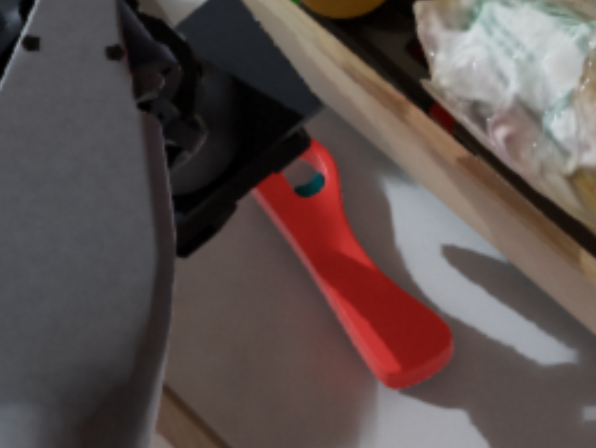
1. From where the camera stands, is pixel (x=66, y=349) or the crumpled plastic bag near (x=580, y=107) closer?
Pixel (x=66, y=349).
2. From where the camera stands, is pixel (x=506, y=221) or pixel (x=98, y=312) closer?
Pixel (x=98, y=312).
3. Compute the norm of the vector from pixel (x=237, y=49) to pixel (x=100, y=186). [feet]
Around 0.6 ft.
4. Say the depth of pixel (x=15, y=5). [feet]
Around 4.7 ft.
5. Report the depth value at pixel (x=237, y=49). [feet]
Around 5.1 ft.
6. Pixel (x=483, y=61) — depth in feet?
Around 5.2 ft.
